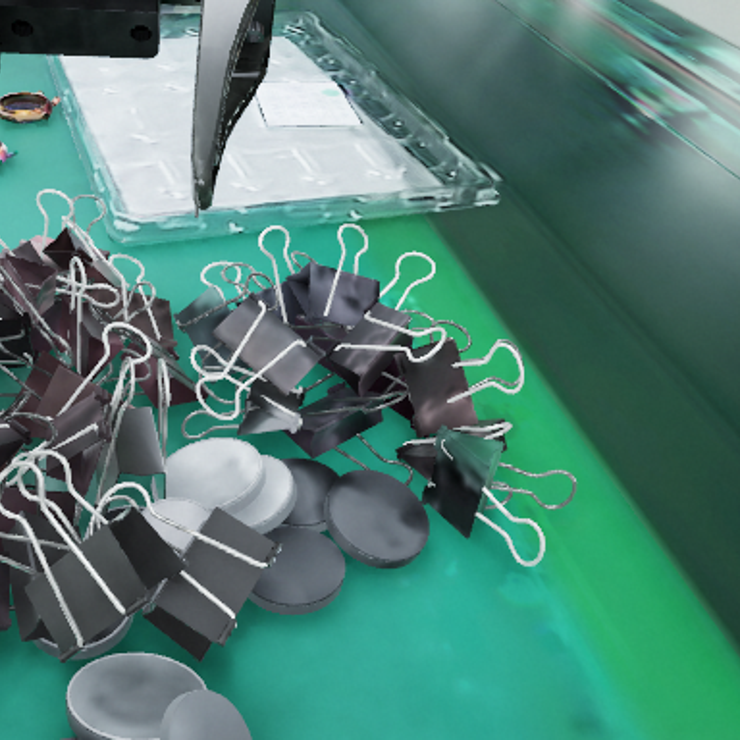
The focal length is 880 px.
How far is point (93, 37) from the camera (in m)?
0.28
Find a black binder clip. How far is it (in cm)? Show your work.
Pixel: (118, 565)
Opposite edges: (18, 460), (127, 616)
Span in the image = √((127 - 18)² + (616 - 460)²) = 190 px
Physical span ≈ 5.9 cm
Depth = focal length × physical span / span in the image = 880 × 5.9 / 190 = 27.3 cm
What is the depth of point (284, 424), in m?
0.38
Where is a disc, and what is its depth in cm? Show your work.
Pixel: (361, 502)
Opposite edges: (327, 494), (425, 543)
Span in the image = √((425 - 327)² + (543 - 494)²) = 110 px
Physical span ≈ 4.2 cm
Depth = focal length × physical span / span in the image = 880 × 4.2 / 110 = 33.6 cm
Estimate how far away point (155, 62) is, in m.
0.72
